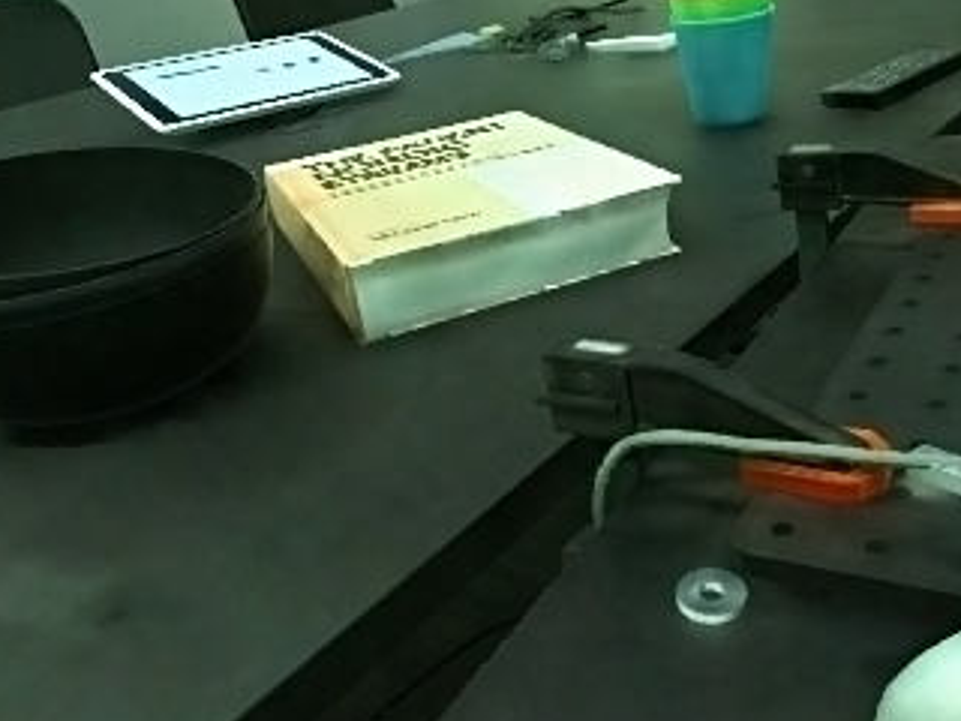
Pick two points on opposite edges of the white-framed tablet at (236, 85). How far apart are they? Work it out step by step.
Actual size ≈ 26.6 cm
Opposite edges: (126, 106), (375, 60)
Size in pixels = √((375 - 126)² + (106 - 60)²) = 253 px
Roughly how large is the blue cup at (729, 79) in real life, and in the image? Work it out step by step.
Actual size ≈ 8.3 cm
Opposite edges: (722, 18), (735, 125)
Size in pixels = √((735 - 722)² + (125 - 18)²) = 108 px
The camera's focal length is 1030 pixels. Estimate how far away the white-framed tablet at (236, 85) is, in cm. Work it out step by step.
Distance from the camera = focal length × actual size / size in pixels = 1030 × 26.6 / 253 = 108.3 cm
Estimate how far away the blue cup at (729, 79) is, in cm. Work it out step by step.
Distance from the camera = focal length × actual size / size in pixels = 1030 × 8.3 / 108 = 79.2 cm
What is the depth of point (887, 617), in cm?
25.3
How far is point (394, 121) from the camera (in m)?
0.981
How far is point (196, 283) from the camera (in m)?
0.441
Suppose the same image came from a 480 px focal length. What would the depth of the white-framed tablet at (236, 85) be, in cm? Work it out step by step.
Distance from the camera = focal length × actual size / size in pixels = 480 × 26.6 / 253 = 50.5 cm
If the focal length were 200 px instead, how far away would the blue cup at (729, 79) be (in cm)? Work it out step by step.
Distance from the camera = focal length × actual size / size in pixels = 200 × 8.3 / 108 = 15.4 cm
